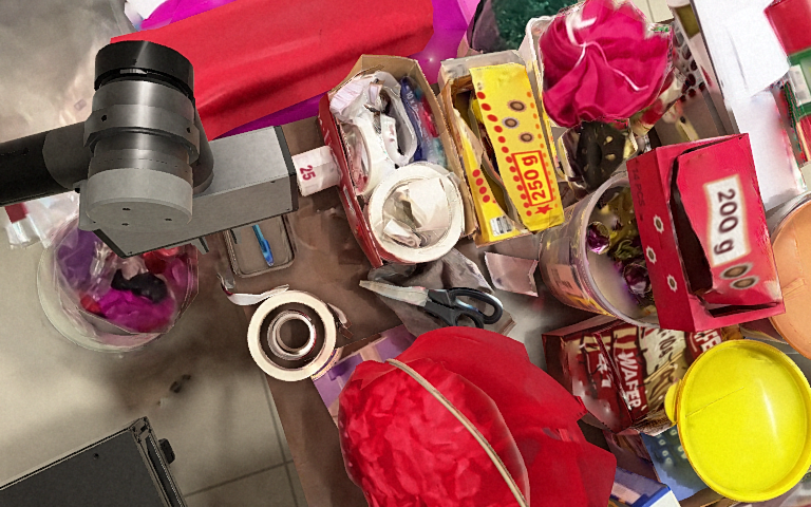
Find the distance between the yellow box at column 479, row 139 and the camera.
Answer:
Approximately 75.0 cm.
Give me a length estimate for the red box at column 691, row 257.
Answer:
Around 18.4 cm, longest side.
